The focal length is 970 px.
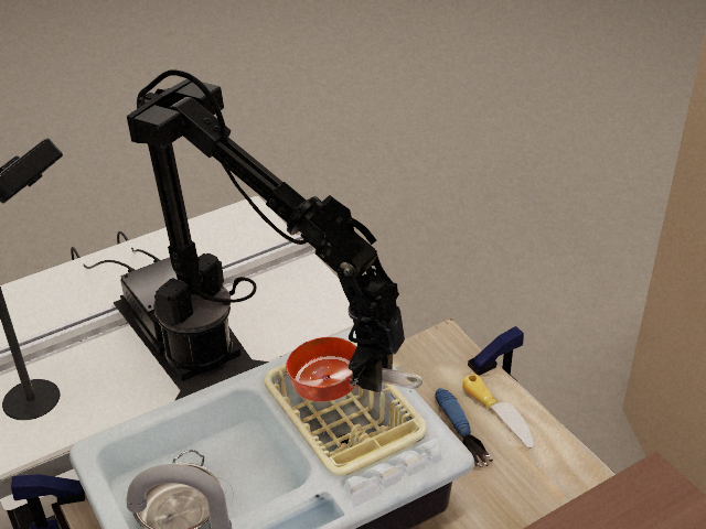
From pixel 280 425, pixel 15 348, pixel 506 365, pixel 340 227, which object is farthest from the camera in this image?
pixel 506 365

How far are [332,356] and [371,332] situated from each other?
14.8 cm

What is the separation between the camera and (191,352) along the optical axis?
4.110 ft

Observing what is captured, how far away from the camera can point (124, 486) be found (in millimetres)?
1147

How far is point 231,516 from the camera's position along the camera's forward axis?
3.645 ft

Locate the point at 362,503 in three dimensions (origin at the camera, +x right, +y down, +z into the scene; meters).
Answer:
(0.010, 0.257, 1.047)

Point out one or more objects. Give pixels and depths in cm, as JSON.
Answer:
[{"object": "grey faucet", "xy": [220, 517], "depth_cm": 93.4}, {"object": "pale yellow dish rack", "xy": [395, 440], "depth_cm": 110.8}, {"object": "yellow-handled knife", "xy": [473, 384], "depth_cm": 128.0}, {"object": "blue fork", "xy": [448, 403], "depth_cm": 125.0}]

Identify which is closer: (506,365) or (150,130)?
(150,130)

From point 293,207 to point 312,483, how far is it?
304 mm

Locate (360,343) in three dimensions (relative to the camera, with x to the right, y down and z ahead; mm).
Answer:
(8, 86, 1057)

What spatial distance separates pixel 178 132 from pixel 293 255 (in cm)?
50.2

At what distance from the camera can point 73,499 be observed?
115.5cm

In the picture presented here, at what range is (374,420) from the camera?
1214 millimetres

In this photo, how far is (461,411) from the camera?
1240mm

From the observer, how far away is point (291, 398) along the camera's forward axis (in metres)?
1.229

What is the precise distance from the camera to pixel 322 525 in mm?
1071

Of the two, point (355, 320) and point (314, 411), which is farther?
point (314, 411)

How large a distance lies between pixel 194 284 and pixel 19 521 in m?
0.414
